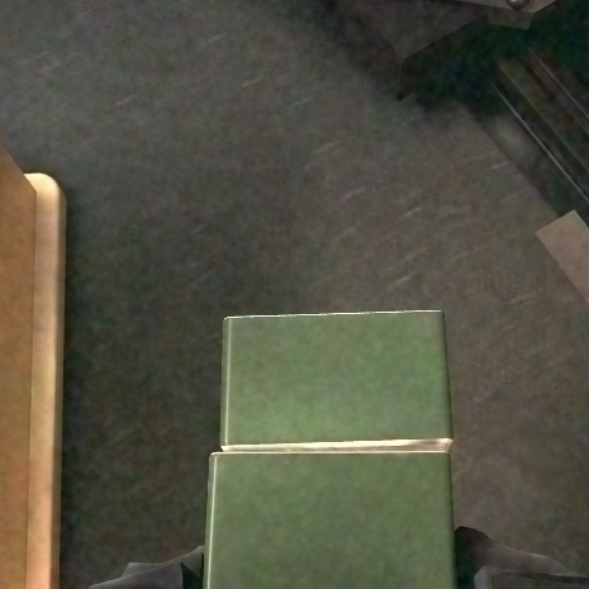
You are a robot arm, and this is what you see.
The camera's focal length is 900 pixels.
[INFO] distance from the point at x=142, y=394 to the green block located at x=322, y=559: 0.159 m.
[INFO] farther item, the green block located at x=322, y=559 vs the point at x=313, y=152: The point at x=313, y=152.
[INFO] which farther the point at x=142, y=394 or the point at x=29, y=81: The point at x=29, y=81.
